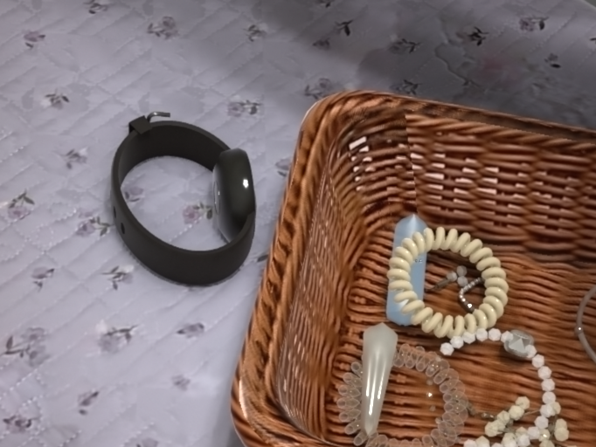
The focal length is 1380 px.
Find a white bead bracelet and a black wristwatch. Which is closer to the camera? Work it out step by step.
White bead bracelet: at (548, 384), depth ≈ 57.7 cm
Black wristwatch: at (186, 145), depth ≈ 65.0 cm
Comparison: 57.7 < 65.0
Closer to the camera: white bead bracelet
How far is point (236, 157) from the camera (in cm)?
62.0
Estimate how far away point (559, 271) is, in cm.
63.1
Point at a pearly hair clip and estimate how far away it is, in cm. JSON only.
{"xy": [378, 376], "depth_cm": 56.2}
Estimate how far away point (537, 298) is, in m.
0.621
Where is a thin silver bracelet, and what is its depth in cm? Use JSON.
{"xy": [592, 354], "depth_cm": 60.1}
